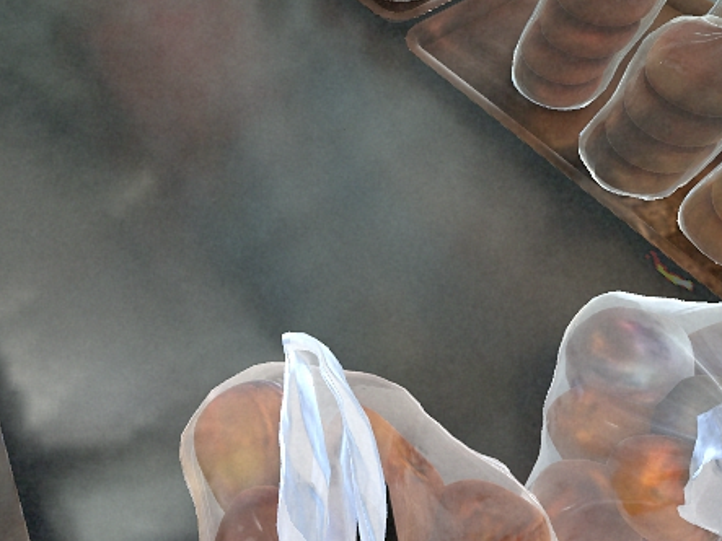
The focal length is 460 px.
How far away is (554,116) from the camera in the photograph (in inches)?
16.73

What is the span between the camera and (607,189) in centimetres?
39.0

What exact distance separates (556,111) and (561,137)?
32 millimetres

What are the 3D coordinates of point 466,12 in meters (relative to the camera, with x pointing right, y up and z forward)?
(0.108, 0.267, 0.473)

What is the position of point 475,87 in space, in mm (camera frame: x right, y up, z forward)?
(106, 174, 435)

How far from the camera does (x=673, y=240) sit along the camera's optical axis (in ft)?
1.220

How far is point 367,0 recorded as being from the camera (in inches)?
18.28

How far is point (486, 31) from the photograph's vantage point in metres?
0.475

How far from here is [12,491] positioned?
6.0 cm

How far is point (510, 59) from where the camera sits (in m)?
0.457

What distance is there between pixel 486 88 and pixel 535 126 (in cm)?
5.9

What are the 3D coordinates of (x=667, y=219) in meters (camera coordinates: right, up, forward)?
(0.241, 0.042, 0.381)

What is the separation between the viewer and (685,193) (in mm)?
395

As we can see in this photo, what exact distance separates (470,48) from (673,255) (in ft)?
0.873

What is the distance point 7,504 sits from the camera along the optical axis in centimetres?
6.2
